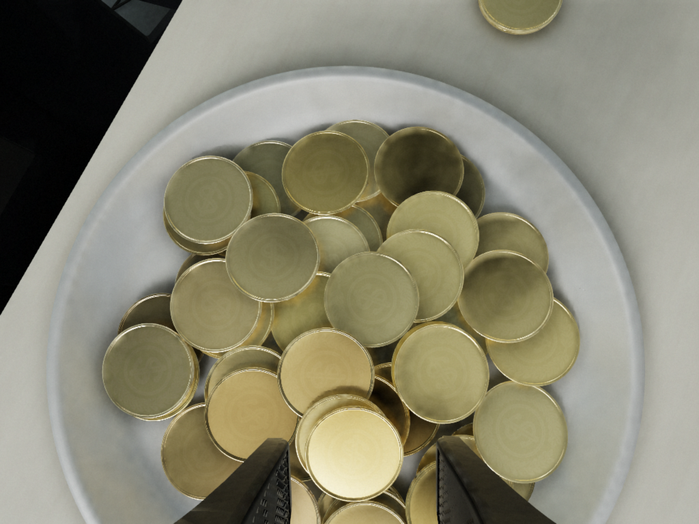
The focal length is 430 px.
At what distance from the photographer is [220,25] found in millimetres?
179

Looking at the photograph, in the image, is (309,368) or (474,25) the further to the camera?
(474,25)

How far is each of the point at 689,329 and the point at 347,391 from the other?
12.9 cm

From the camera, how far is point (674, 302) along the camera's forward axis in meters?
0.160

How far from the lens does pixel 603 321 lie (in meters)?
0.148

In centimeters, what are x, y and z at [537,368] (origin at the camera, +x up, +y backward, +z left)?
(-3.8, -15.2, -6.7)

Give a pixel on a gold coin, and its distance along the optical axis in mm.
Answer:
[357, 462], 145 mm

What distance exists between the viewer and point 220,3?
7.09 inches

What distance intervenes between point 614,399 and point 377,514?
89 mm

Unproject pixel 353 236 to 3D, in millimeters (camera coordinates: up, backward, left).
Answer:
(9, -157, -2)

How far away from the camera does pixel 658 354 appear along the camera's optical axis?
158 millimetres

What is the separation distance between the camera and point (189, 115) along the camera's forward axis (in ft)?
0.507

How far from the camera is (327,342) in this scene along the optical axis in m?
0.147

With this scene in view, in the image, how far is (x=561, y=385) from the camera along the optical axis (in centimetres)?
15.5

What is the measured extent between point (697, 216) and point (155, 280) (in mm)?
209

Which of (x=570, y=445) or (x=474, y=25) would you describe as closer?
(x=570, y=445)

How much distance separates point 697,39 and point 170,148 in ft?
0.697
